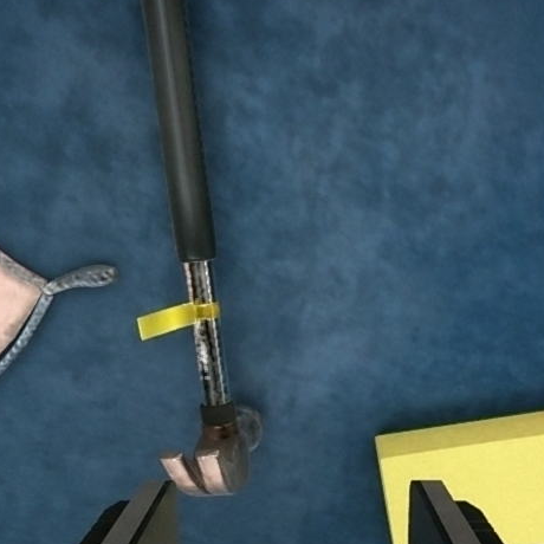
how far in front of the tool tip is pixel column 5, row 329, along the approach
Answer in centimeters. 17.0cm
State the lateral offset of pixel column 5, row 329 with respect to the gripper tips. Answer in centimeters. 14.5cm to the left
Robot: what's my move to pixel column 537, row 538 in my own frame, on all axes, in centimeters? 12.6cm to the right, then 8.9cm down, then 17.2cm forward
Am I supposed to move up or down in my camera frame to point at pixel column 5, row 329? Up
